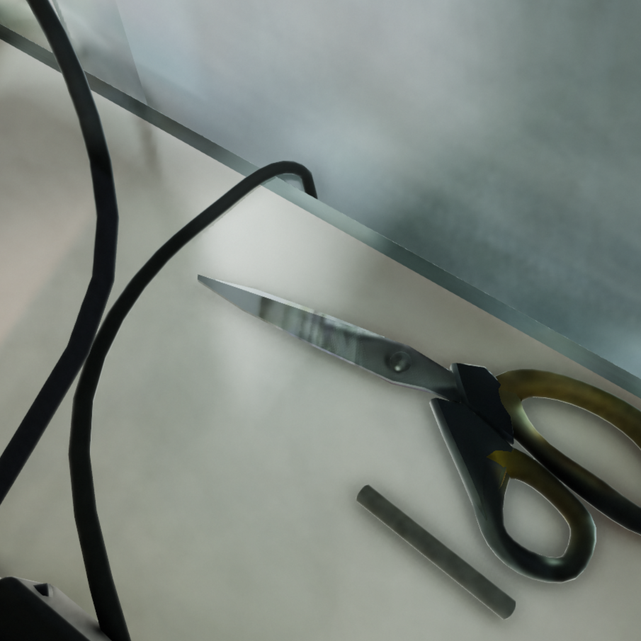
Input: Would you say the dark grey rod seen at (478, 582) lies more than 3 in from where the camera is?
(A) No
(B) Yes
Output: B
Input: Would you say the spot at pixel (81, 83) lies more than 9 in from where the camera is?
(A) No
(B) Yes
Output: A
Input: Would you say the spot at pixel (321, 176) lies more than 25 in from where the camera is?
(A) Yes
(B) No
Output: B
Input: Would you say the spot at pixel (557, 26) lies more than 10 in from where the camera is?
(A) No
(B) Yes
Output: A
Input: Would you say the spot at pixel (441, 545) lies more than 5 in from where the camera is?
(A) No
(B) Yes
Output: B
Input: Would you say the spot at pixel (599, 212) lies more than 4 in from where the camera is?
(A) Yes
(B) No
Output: A
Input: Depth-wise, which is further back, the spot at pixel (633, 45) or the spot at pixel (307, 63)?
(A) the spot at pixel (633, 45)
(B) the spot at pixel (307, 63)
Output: B
